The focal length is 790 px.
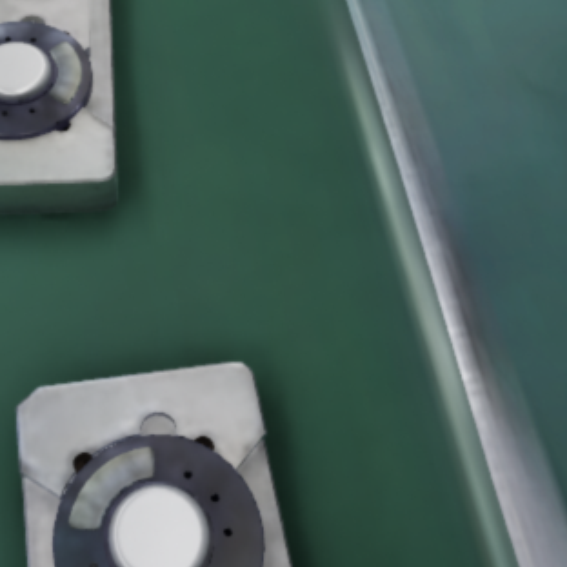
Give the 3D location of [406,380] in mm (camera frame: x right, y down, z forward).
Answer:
(25, 21, 178)

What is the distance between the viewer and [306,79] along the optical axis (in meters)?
0.217

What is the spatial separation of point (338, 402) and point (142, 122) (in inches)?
3.43

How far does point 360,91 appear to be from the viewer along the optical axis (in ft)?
0.712

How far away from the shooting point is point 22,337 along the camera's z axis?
168 millimetres

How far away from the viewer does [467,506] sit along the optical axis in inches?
6.57

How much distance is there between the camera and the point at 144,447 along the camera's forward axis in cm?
14.5

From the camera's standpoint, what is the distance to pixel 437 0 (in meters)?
0.237

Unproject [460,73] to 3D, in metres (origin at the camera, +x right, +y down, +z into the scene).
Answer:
(0.047, -0.057, 0.224)

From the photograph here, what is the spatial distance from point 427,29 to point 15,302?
0.139 metres

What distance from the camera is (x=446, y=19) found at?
23.4 cm

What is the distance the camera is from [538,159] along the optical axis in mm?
213

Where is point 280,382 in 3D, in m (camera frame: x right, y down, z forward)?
(-0.001, 0.021, 0.173)

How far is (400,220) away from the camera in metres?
0.198
